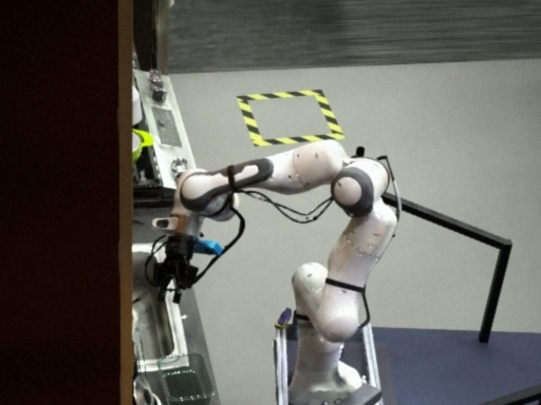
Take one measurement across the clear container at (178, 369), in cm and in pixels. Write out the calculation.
Physical span ≈ 13.0 cm
Edge pixels: (163, 388), (211, 375)
Span in the image = √((211 - 163)² + (388 - 375)²) = 50 px
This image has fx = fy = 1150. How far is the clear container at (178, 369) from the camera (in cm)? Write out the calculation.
Distance from the camera = focal length × physical span / span in the image = 1150 × 13.0 / 50 = 299.0 cm
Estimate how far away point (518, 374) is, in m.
3.25
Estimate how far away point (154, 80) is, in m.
4.09
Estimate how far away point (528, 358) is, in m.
3.31
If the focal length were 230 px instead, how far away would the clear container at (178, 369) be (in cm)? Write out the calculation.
Distance from the camera = focal length × physical span / span in the image = 230 × 13.0 / 50 = 59.8 cm
